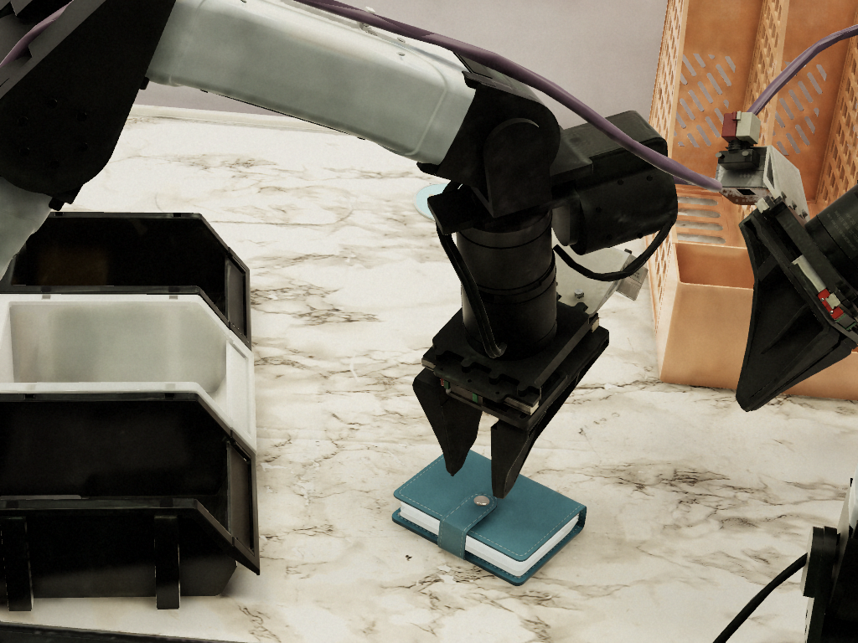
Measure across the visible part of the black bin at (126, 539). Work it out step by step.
Physical size ≈ 13.3 cm
Edge pixels: (128, 392), (130, 596)
Size in the image = √((130 − 128)² + (596 − 392)²) = 204 px
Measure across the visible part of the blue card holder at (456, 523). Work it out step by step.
Physical size ≈ 11.0 cm
Edge pixels: (412, 477), (559, 550)
Size in the image = √((559 − 412)² + (550 − 477)²) = 164 px
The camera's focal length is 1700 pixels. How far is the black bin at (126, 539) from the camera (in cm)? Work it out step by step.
Depth = focal length × physical size / size in the image = 1700 × 13.3 / 204 = 110.8 cm
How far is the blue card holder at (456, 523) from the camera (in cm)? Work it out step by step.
Depth = focal length × physical size / size in the image = 1700 × 11.0 / 164 = 114.0 cm
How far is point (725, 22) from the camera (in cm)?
148.0
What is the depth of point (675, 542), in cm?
114.0
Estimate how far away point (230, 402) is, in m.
1.16
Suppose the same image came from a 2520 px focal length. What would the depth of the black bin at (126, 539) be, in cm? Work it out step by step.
Depth = focal length × physical size / size in the image = 2520 × 13.3 / 204 = 164.3 cm
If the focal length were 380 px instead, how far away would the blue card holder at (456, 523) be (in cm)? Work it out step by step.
Depth = focal length × physical size / size in the image = 380 × 11.0 / 164 = 25.5 cm
